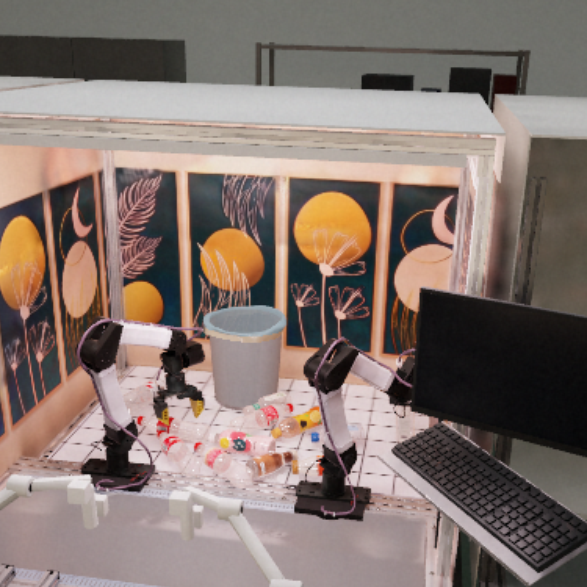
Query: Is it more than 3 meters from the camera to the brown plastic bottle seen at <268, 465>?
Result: no
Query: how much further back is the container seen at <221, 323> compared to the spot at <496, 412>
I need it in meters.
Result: 1.19 meters
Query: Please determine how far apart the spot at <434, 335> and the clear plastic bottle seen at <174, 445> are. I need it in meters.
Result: 1.01 meters
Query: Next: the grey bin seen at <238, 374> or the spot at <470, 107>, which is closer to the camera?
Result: the spot at <470, 107>
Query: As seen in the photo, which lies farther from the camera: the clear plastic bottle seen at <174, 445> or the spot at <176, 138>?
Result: the clear plastic bottle seen at <174, 445>
